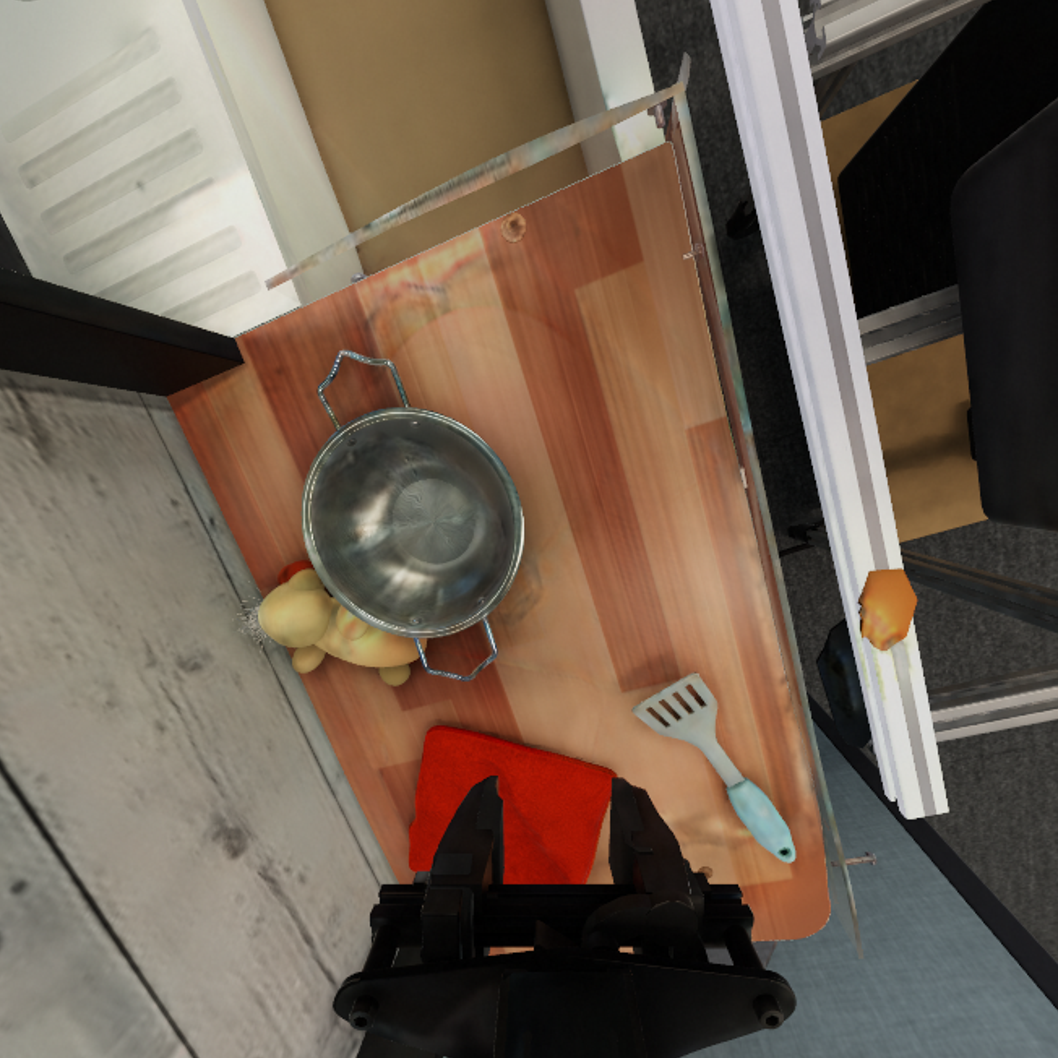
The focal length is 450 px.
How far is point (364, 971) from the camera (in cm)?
10.0
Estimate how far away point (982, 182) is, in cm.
15.1
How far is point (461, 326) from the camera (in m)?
0.194
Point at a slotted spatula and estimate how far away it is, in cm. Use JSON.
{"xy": [768, 836], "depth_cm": 22.9}
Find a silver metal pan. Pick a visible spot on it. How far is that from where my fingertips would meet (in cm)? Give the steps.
Where the fingertips would meet: pixel (553, 808), depth ≈ 16.2 cm
Silver metal pan: pixel (411, 560), depth ≈ 22.3 cm
Ahead = object depth − fingertip depth = 22.3 − 16.2 = 6.1 cm
Right of the fingertips ≈ -6.8 cm
Down from the fingertips ≈ -9.2 cm
Total distance = √(ahead² + right² + down²) = √(6.1² + (-6.8)² + (-9.2)²) = 13.0 cm
